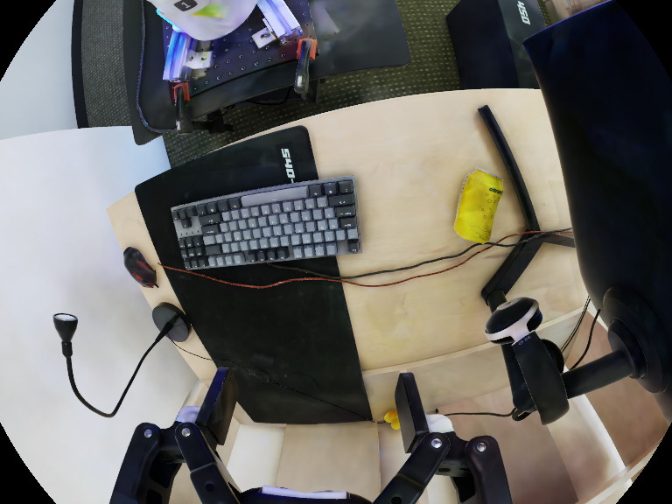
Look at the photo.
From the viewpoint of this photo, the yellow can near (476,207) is 38 cm away.
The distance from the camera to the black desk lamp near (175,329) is 57 cm.
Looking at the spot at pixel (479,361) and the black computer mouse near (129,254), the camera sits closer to the black computer mouse near (129,254).
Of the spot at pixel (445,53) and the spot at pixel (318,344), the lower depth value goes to the spot at pixel (318,344).
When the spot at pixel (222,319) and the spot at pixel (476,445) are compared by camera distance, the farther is the spot at pixel (222,319).
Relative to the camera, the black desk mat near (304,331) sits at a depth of 56 cm.
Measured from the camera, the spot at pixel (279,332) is 56 cm away.
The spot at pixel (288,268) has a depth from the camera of 49 cm.
